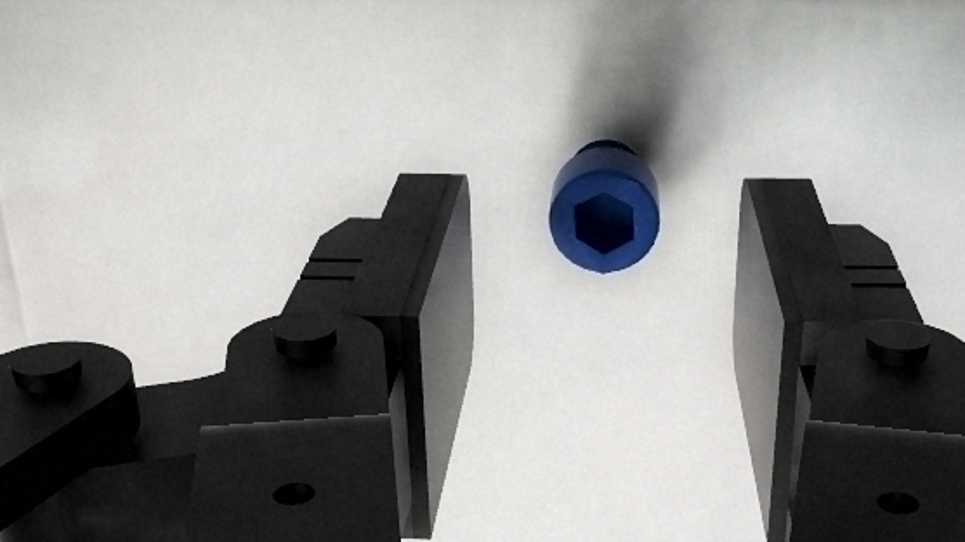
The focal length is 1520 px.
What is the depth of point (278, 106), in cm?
18.0
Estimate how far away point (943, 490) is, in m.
0.09
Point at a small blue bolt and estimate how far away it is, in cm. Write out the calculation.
Position in the image: (590, 228)
Opposite edges: (550, 206), (659, 206)
Apparent span = 659 - 550 = 109 px
Actual span ≈ 1.2 cm
Depth = focal length * actual span / apparent span = 1520 * 1.2 / 109 = 16.7 cm
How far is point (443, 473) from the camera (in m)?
0.14
